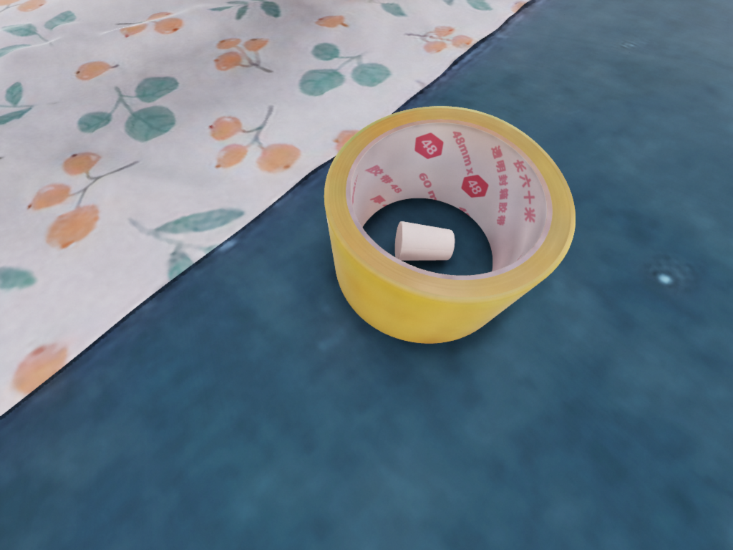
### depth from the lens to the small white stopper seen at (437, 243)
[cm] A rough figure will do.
The camera depth at the small white stopper seen at (437, 243) is 15 cm.

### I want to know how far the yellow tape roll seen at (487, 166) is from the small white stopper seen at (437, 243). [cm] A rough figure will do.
The yellow tape roll seen at (487, 166) and the small white stopper seen at (437, 243) are 4 cm apart.

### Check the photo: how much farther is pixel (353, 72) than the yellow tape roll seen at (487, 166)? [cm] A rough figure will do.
From the viewpoint, pixel (353, 72) is farther than the yellow tape roll seen at (487, 166) by approximately 9 cm.

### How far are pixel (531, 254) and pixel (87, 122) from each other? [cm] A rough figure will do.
Pixel (87, 122) lies at a distance from pixel (531, 254) of about 29 cm.

